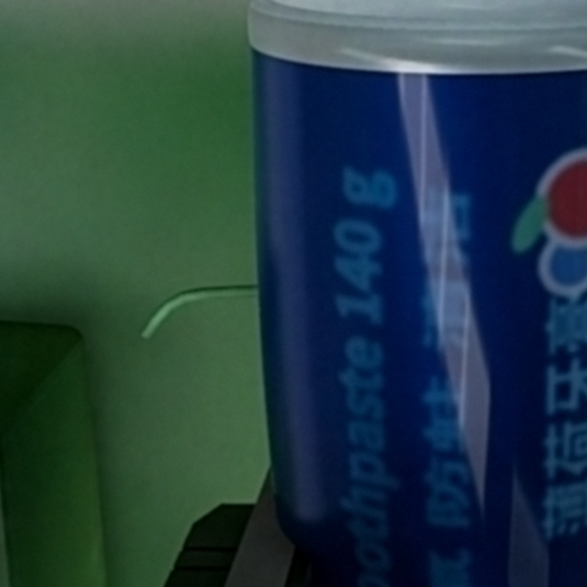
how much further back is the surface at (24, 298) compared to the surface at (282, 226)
107mm
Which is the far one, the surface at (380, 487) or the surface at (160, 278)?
the surface at (160, 278)
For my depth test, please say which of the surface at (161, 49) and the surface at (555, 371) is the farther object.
the surface at (161, 49)
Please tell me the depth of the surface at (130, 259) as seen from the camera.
222mm
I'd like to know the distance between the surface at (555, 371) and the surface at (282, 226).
25mm
